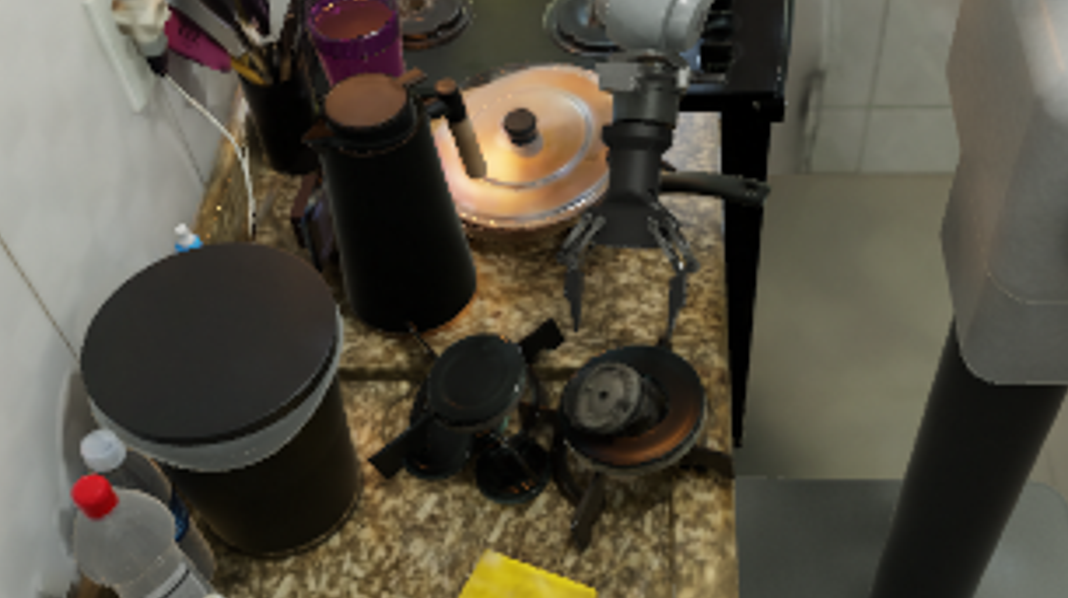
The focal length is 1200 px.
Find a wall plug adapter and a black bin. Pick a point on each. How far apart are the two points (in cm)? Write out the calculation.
Wall plug adapter: at (148, 15), depth ≈ 108.9 cm
Black bin: at (173, 379), depth ≈ 96.6 cm
Difference in the image plane ≈ 34.2 cm
Depth difference = 108.9 - 96.6 = 12.3 cm
Straight-line distance = sqrt(difference in the image plane^2 + depth difference^2) = sqrt(34.2^2 + 12.3^2) = 36.3 cm
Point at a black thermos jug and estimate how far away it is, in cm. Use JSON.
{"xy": [418, 253], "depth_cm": 119.0}
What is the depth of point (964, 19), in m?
0.992
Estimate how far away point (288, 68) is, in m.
1.365
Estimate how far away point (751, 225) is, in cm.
169.6
